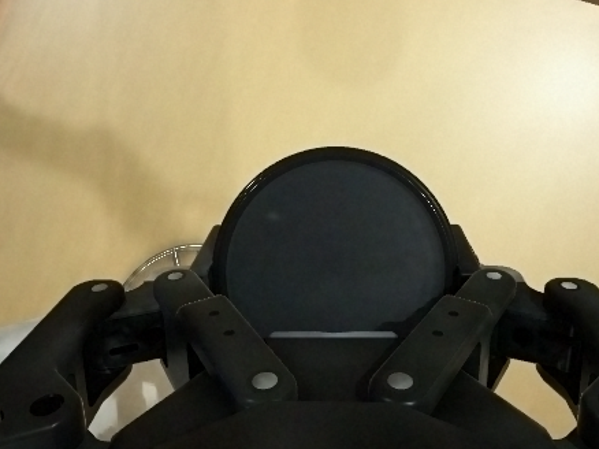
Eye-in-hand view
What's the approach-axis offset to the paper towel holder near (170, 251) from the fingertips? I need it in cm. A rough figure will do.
19
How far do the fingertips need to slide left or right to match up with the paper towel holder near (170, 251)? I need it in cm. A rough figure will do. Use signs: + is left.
12
